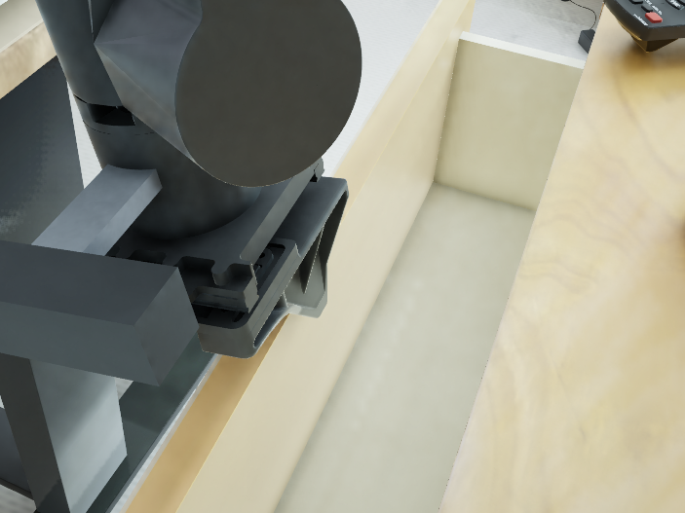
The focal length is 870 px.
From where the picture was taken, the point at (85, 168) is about 160.1 centimetres away.
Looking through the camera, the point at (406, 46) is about 198.0 centimetres away.
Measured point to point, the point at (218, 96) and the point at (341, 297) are 30.5 centimetres apart.
